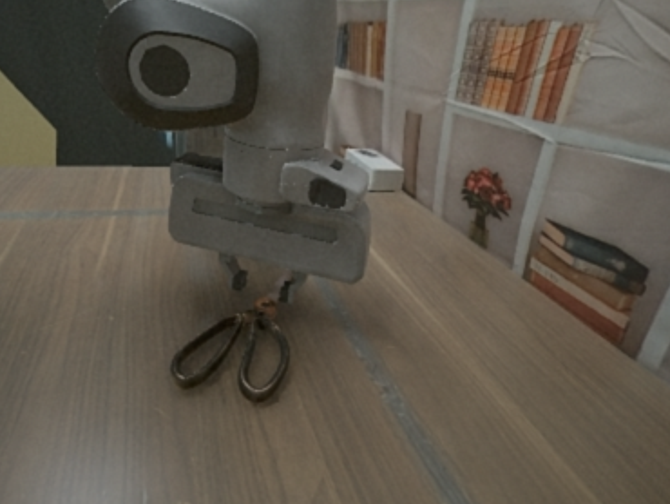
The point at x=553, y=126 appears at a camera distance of 48.8 centimeters.
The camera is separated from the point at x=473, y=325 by 46.0 centimeters.
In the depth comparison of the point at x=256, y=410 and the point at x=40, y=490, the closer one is the point at x=40, y=490.
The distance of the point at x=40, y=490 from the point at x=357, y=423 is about 21.3 centimeters.
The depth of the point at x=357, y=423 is 32.6 centimeters.
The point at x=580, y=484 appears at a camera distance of 31.3 centimeters.
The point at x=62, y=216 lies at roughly 54.2 centimeters from the camera.
